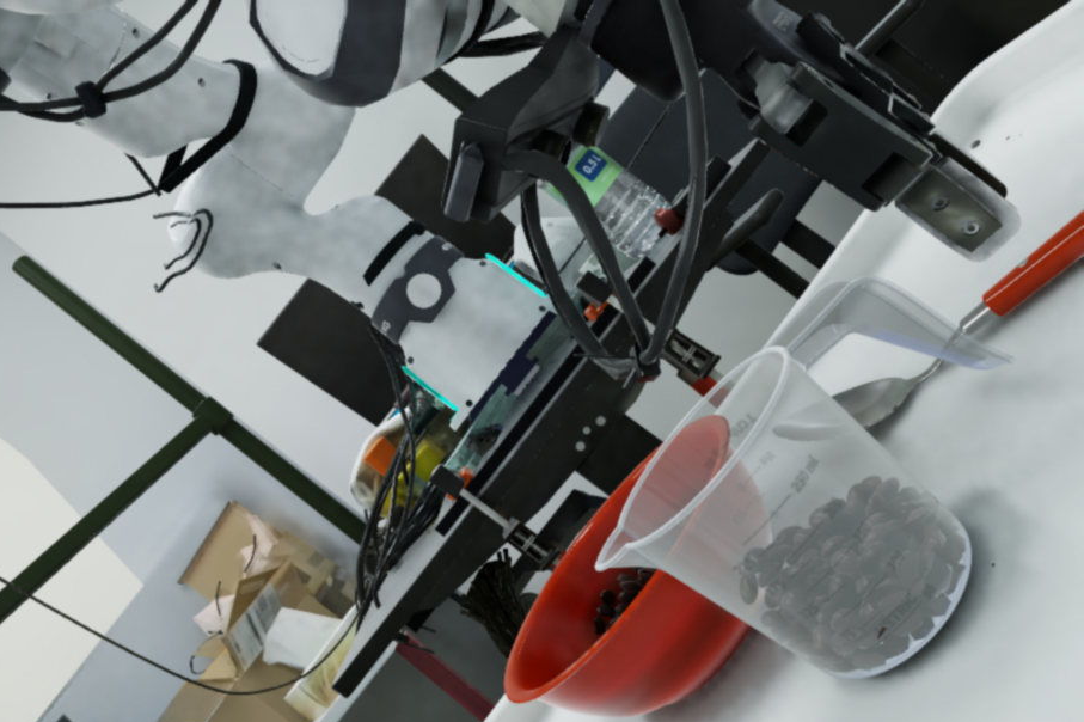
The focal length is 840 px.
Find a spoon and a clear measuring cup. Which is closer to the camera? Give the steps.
Spoon: at (1002, 292), depth ≈ 33.5 cm
Clear measuring cup: at (758, 457), depth ≈ 23.6 cm
Comparison: 23.6 < 33.5
Answer: clear measuring cup
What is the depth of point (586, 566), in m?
0.463
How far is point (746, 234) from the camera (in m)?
1.396
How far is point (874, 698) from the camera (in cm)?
25.4
